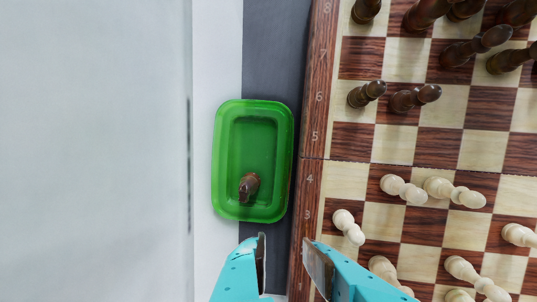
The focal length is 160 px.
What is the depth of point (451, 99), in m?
0.114
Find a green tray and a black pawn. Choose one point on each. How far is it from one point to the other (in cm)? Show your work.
Green tray: at (265, 147), depth ≈ 15.2 cm
Black pawn: at (374, 89), depth ≈ 9.1 cm
Gap in the image plane ≈ 7.0 cm
Depth gap = 15.2 - 9.1 = 6.1 cm
Total distance = sqrt(gap in the image plane^2 + depth gap^2) = sqrt(7.0^2 + 6.1^2) = 9.3 cm
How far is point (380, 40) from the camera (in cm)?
11.5
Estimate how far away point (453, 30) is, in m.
0.111
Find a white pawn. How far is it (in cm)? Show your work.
Position in the image: (341, 217)
Edge pixels: (335, 211), (363, 243)
Apparent span = sqrt((363 - 335)^2 + (243 - 211)^2) = 43 px
Actual span ≈ 2.9 cm
Distance = focal length * actual span / apparent span = 160 * 2.9 / 43 = 10.8 cm
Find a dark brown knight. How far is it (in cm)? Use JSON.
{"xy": [253, 181], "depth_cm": 13.3}
